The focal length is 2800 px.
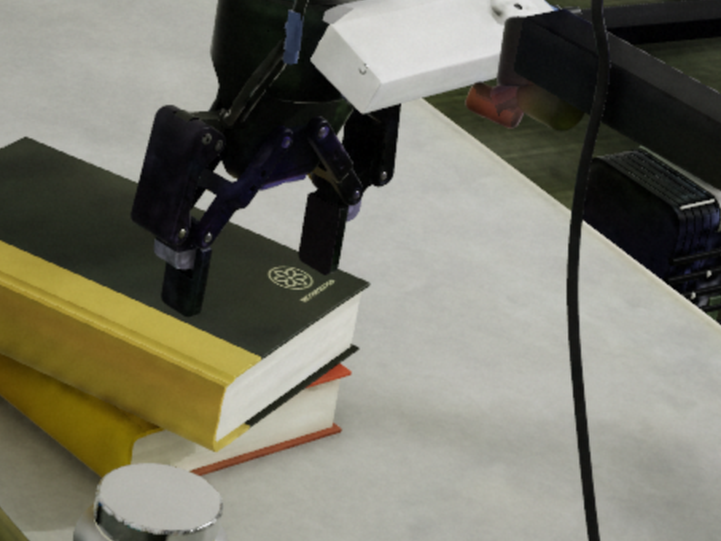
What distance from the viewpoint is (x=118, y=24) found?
207.8 centimetres

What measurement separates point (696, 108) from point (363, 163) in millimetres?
385

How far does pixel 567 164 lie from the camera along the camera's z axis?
3.100m

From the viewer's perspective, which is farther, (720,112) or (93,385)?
(93,385)

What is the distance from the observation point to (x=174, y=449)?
1.520m

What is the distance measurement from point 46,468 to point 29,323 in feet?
0.261

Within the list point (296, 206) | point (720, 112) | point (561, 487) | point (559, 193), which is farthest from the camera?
point (559, 193)

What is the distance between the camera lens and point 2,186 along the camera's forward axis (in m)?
1.611

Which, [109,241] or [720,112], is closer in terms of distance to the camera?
[720,112]

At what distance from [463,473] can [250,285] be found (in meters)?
0.165

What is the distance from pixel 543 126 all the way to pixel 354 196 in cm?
184.2

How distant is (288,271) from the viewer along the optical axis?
1.583 m

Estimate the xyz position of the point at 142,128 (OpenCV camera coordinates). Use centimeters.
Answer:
(-15.0, -9.8, 192.6)

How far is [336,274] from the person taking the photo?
1.591m

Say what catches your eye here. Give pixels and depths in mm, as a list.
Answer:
- round silver container (161,521): 1375 mm

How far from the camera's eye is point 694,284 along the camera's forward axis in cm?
270.5

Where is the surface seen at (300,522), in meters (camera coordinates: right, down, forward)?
(-0.033, 0.137, 1.517)

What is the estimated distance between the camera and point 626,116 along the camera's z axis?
102.6 cm
